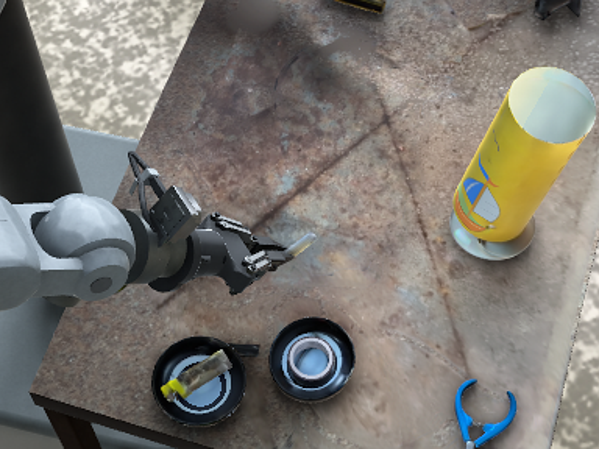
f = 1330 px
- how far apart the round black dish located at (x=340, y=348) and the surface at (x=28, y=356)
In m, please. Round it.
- About 0.8 metres apart.
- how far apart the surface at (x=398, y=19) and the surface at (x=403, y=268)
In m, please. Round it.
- About 0.4 metres apart.
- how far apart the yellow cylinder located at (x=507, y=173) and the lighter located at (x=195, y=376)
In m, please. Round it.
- About 0.4 metres apart.
